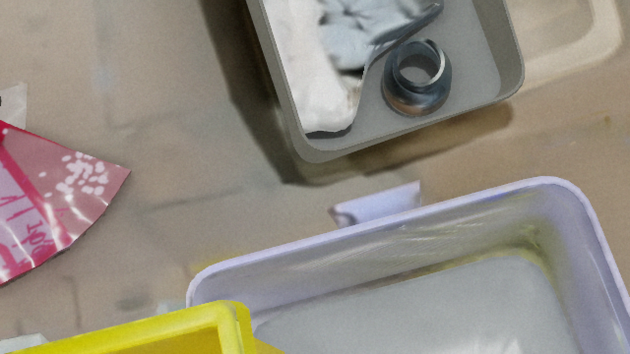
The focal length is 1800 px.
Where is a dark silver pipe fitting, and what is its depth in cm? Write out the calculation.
Pixel: (405, 92)
Edge pixels: (383, 77), (451, 77)
Size in pixels = 451 - 383 = 68 px
Actual size ≈ 4.6 cm
Depth = focal length · actual size / size in pixels = 1800 · 4.6 / 68 = 121.8 cm
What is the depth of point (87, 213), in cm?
121.4
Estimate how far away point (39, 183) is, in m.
1.21
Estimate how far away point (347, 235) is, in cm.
106.3
